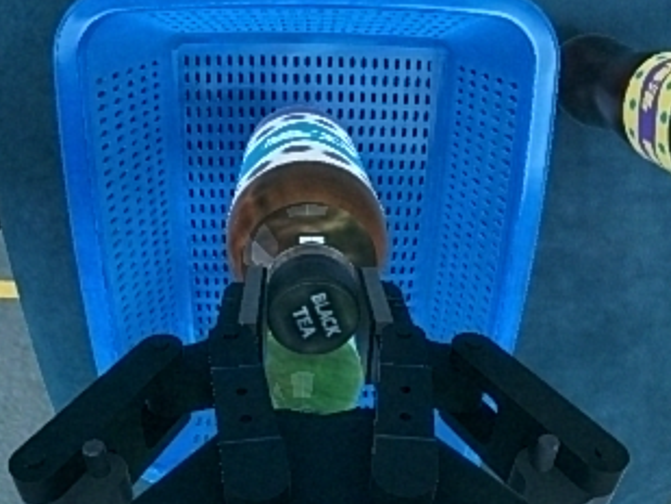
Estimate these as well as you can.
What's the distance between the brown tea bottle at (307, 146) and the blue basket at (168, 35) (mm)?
Roughly 177 mm.
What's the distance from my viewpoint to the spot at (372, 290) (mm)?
Roughly 176 mm.
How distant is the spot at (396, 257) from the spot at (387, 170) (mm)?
Roughly 70 mm.
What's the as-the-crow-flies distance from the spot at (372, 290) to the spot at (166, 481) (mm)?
Roughly 91 mm.
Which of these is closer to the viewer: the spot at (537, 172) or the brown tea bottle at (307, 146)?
The brown tea bottle at (307, 146).
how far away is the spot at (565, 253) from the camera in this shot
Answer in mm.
Roughly 452 mm.
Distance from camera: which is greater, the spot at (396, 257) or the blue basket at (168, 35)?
The spot at (396, 257).
